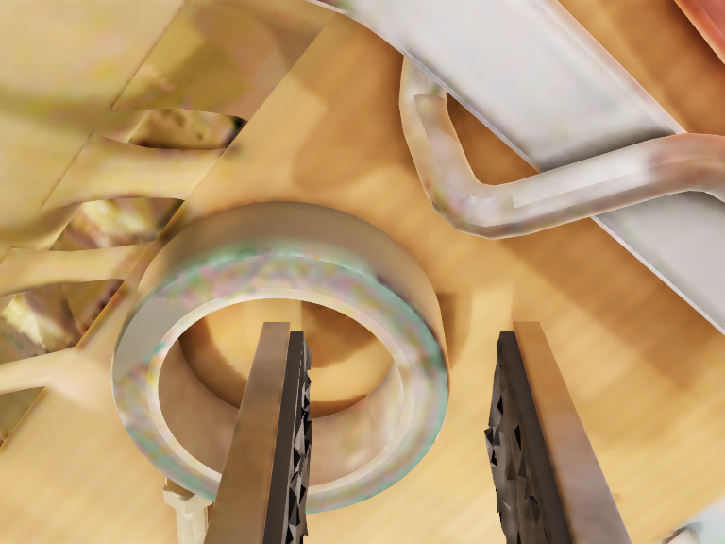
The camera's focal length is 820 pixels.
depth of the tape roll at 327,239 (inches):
4.6
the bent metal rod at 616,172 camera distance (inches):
3.4
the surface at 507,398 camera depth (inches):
4.4
